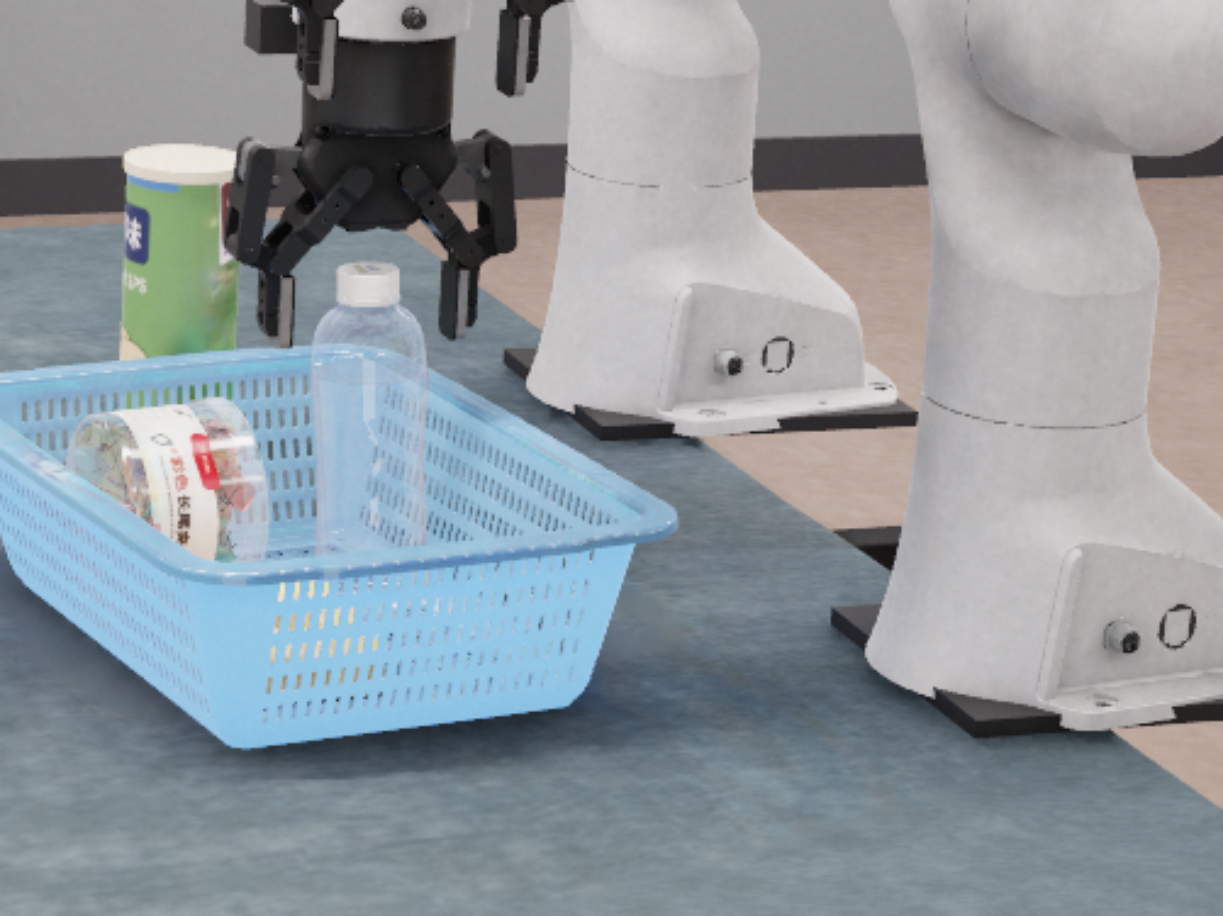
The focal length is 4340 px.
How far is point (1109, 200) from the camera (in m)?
2.11
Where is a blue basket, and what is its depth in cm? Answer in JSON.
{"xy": [154, 590], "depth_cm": 203.1}
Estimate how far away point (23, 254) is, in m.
2.89
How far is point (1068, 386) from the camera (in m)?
2.08
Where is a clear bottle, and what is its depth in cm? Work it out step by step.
Pixel: (361, 510)
Endpoints: (316, 428), (423, 428)
Span in pixels = 423 - 316 = 107 px
Physical span: about 5.4 cm
Distance from the camera = focal length * physical span / span in pixels = 4340 * 5.4 / 107 = 219.0 cm
